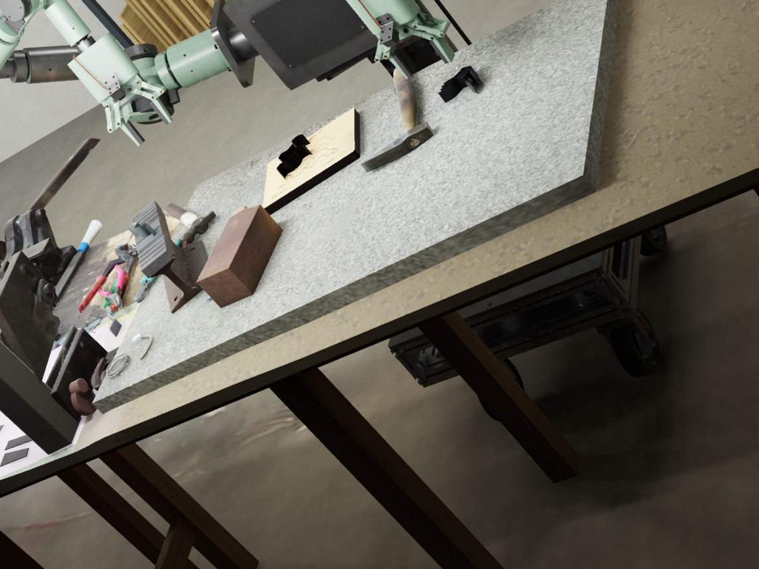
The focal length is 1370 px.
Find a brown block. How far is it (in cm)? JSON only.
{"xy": [249, 244], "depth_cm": 226.3}
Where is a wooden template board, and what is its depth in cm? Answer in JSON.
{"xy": [346, 132], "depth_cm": 244.4}
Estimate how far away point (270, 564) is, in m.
3.306
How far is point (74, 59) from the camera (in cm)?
253.2
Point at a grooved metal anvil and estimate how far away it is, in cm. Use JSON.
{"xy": [156, 257], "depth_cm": 230.5}
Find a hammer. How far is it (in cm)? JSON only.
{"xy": [411, 131], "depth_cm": 225.7}
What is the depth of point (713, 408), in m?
2.762
